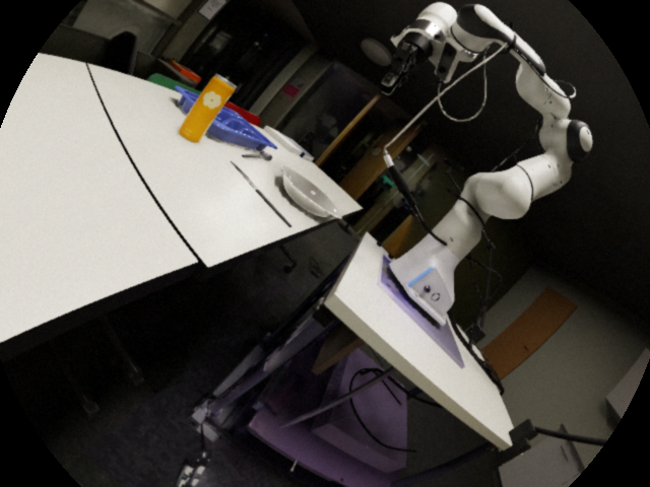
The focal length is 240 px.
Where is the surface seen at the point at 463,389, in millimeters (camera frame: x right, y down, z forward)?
(297, 313, 382)

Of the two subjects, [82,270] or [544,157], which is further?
[544,157]

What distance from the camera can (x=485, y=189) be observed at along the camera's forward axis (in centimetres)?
45.0

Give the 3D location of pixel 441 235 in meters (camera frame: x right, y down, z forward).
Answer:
(0.276, -0.018, 0.518)

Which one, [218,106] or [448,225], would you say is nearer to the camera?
[218,106]

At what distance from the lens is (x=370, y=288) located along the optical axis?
44.5 cm

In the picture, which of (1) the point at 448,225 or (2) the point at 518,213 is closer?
(2) the point at 518,213

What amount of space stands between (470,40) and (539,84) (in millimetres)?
215

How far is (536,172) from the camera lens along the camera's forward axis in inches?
16.00

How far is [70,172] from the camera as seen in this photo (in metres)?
0.134

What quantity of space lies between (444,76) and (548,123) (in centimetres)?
35.6

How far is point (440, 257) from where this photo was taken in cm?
51.3

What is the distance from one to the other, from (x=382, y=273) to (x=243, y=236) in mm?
353

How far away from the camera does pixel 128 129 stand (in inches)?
10.43

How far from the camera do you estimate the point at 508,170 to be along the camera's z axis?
0.421 m

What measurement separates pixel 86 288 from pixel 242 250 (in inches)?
7.68

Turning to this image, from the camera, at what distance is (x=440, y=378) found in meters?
0.346
